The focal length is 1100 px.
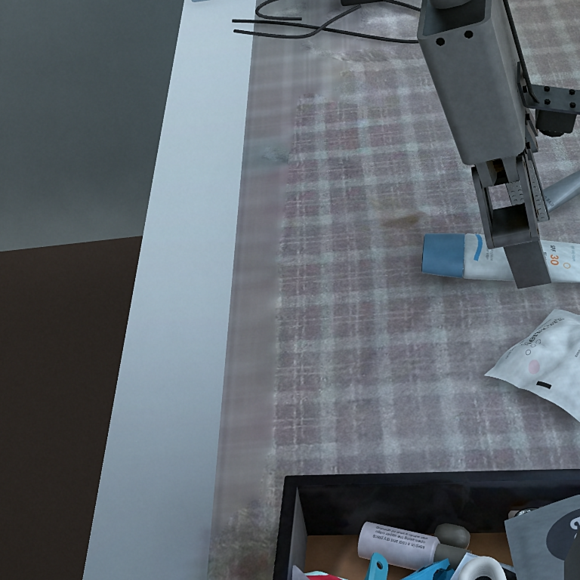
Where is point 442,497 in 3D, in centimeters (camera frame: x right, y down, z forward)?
(8.5, 11.5, 61.0)

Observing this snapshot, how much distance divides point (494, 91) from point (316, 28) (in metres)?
0.514

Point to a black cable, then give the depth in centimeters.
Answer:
(333, 30), 112.5 centimeters

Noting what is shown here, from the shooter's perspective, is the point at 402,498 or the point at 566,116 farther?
the point at 566,116

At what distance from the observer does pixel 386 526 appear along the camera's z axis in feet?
2.001

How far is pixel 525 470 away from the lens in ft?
1.969

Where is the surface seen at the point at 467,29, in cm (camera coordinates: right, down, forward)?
(10.2, -14.9, 62.9)

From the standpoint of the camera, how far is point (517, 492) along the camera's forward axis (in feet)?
1.974

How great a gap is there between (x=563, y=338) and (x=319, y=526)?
0.668 ft

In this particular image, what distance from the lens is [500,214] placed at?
2.356ft

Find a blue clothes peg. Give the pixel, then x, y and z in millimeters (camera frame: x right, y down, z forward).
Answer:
(381, 575), at (46, 144, 555)

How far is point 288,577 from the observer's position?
571 millimetres

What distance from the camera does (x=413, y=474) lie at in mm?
609

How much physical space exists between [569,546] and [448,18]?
30.9 centimetres

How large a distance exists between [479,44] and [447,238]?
197 millimetres

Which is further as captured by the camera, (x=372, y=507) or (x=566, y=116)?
(x=566, y=116)

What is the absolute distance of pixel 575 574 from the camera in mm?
63

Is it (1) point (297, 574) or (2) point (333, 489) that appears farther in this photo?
(2) point (333, 489)

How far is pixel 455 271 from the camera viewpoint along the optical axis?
0.790m
